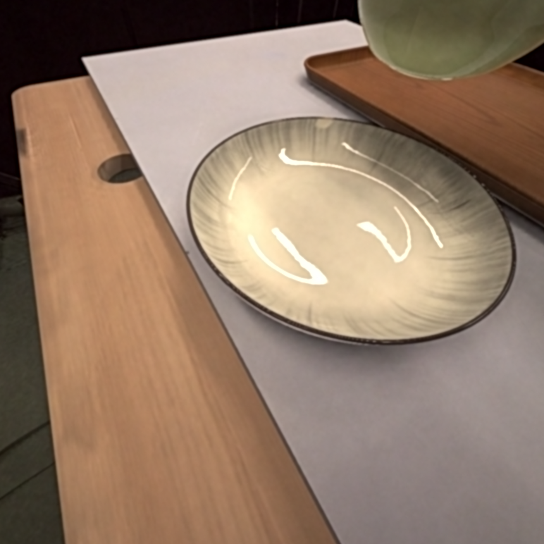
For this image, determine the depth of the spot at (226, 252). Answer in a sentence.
Looking through the camera, the spot at (226, 252) is about 128 millimetres away.

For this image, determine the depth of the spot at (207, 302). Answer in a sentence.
Looking through the camera, the spot at (207, 302) is about 145 millimetres away.

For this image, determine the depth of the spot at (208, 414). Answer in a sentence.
Looking through the camera, the spot at (208, 414) is about 109 millimetres away.

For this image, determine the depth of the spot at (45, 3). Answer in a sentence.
Looking through the camera, the spot at (45, 3) is about 757 millimetres away.

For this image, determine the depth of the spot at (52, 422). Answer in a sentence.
Looking through the camera, the spot at (52, 422) is about 98 millimetres away.

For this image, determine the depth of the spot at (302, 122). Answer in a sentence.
Looking through the camera, the spot at (302, 122) is about 185 millimetres away.

